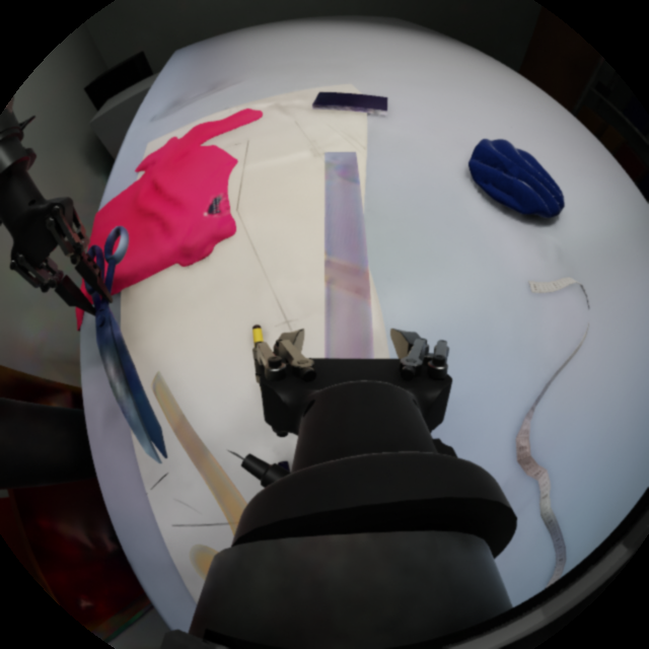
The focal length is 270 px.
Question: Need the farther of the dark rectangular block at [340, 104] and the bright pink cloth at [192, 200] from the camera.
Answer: The dark rectangular block lies farther out.

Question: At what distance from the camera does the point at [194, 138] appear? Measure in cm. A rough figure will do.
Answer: Its depth is about 42 cm.

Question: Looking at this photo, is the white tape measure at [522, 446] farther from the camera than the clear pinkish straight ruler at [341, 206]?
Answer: No.

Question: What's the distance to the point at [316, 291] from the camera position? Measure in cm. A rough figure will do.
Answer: It's about 30 cm away.

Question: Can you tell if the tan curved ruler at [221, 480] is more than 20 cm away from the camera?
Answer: Yes.

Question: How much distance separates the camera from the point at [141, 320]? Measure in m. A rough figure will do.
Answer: It's roughly 0.30 m from the lens.

